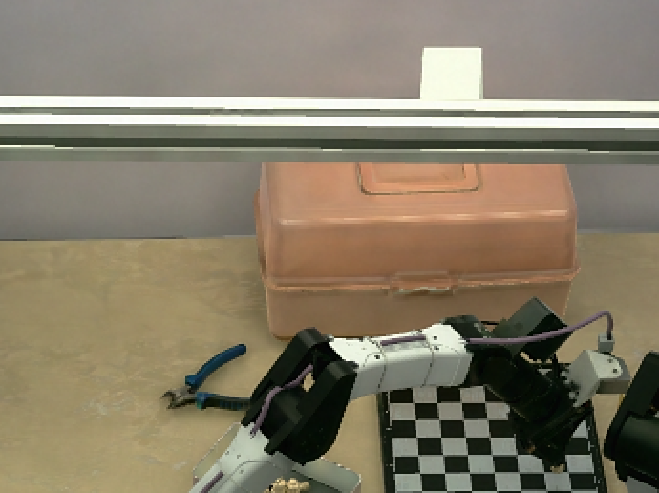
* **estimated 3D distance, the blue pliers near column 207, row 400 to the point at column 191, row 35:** 0.49 m
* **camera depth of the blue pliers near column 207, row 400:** 3.12 m
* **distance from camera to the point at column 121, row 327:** 3.25 m
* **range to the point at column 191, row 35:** 3.19 m
